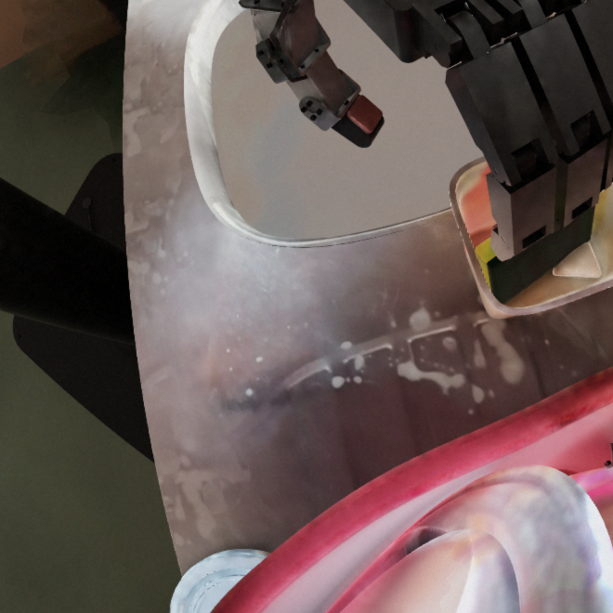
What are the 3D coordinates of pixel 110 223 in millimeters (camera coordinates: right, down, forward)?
(-451, -178, 1087)

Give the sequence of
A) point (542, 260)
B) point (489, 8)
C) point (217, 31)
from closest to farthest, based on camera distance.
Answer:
point (489, 8)
point (542, 260)
point (217, 31)

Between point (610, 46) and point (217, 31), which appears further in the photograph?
point (217, 31)

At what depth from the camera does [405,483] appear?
187 millimetres

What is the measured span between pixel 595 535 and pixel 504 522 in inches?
1.95

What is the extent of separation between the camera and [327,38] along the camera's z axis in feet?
0.952

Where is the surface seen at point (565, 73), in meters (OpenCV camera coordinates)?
(0.115, -0.103, 0.188)

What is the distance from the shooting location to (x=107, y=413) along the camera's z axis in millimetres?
1003

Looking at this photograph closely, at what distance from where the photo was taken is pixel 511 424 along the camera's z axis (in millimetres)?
180

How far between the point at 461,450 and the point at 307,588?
4.23 inches

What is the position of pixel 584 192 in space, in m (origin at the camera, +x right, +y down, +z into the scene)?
(0.149, -0.059, 0.238)

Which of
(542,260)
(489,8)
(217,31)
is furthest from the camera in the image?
(217,31)

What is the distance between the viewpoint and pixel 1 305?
0.602 meters

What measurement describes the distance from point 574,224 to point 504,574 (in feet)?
0.961

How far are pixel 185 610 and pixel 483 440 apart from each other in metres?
0.354

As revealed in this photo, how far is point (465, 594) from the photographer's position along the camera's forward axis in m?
0.129

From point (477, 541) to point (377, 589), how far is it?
0.078m

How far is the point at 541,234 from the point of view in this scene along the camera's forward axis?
260 mm

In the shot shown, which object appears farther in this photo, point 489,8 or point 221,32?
point 221,32

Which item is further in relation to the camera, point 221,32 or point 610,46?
point 221,32

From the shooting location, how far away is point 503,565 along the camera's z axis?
12.6cm

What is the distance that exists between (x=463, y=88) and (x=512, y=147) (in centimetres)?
3.4

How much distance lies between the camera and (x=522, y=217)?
0.760 feet
